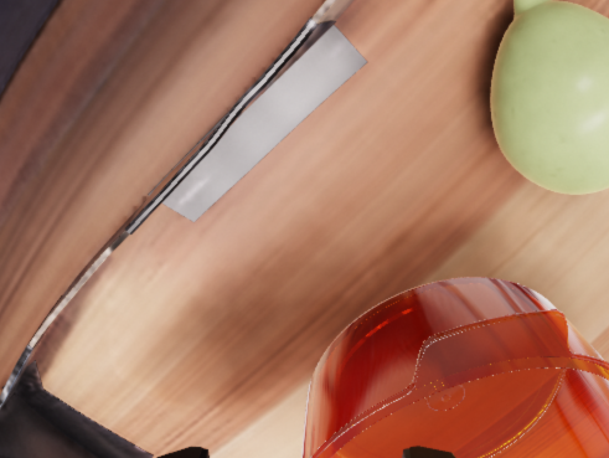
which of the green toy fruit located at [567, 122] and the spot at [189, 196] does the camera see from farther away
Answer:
spot at [189, 196]
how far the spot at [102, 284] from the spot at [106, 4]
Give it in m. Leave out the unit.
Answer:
0.069
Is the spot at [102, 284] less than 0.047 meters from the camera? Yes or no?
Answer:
No
